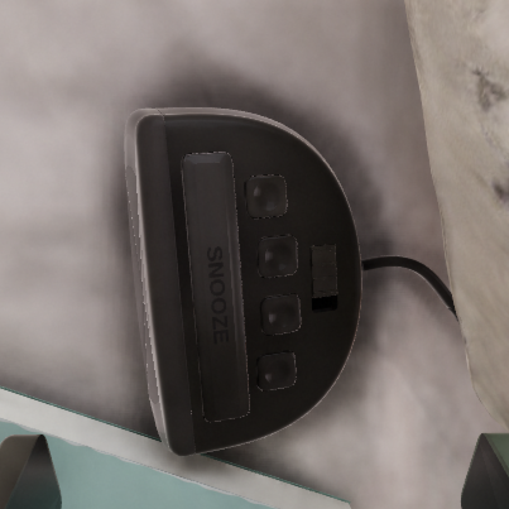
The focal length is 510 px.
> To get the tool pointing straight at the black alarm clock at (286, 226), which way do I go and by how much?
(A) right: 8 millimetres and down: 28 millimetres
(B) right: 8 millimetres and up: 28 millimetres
(B) right: 8 millimetres and up: 28 millimetres
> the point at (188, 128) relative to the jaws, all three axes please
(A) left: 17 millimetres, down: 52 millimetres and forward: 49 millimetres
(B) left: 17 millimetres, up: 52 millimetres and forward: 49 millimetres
(B) left: 17 millimetres, up: 52 millimetres and forward: 49 millimetres
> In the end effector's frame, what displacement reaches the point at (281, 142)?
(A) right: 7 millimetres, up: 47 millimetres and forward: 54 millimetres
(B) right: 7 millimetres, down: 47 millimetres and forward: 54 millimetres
(A) right: 7 millimetres, up: 47 millimetres and forward: 54 millimetres
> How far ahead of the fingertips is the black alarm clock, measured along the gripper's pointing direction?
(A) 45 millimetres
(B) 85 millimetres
(A) 45 millimetres
